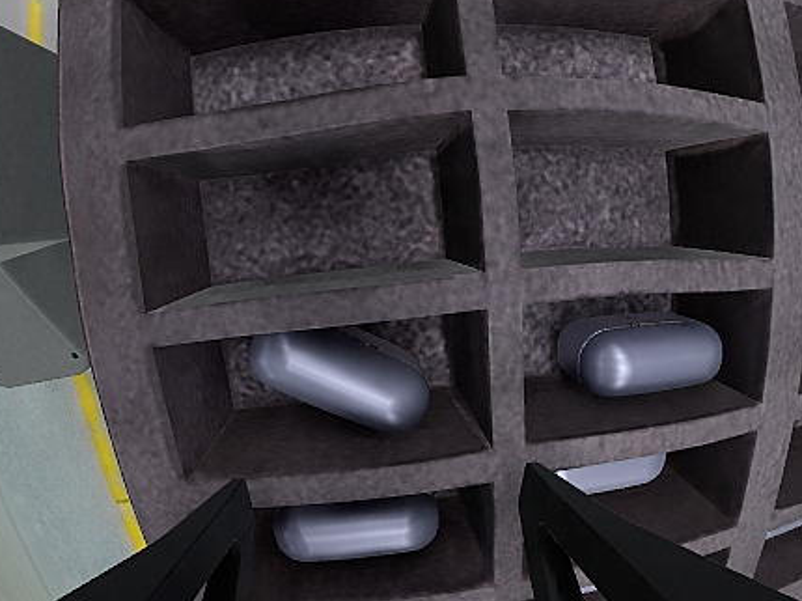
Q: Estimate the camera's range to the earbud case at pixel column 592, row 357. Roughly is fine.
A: 6 inches
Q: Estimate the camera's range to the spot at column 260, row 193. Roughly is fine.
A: 7 inches
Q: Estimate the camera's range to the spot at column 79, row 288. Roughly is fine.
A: 5 inches
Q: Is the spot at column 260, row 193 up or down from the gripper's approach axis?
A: up
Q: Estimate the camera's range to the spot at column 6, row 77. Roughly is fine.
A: 9 inches
